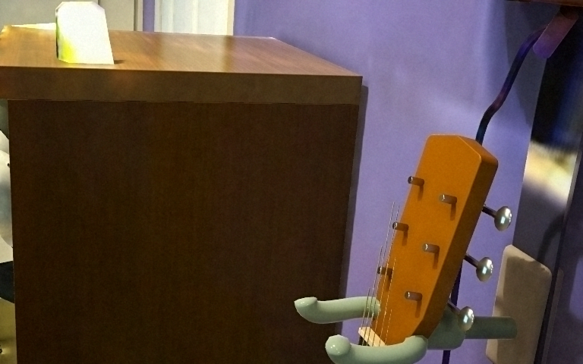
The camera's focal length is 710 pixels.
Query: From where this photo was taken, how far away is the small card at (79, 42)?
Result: 75.5 centimeters.
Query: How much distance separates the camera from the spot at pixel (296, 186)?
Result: 84.5 centimeters.
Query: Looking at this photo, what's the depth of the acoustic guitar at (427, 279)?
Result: 48.8 centimeters.
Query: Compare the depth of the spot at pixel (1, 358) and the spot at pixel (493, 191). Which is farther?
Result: The spot at pixel (1, 358).
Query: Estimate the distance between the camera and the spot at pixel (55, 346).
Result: 81.5 centimeters.
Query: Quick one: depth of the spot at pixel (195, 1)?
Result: 183.8 centimeters.
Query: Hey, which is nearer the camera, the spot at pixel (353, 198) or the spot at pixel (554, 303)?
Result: The spot at pixel (554, 303).
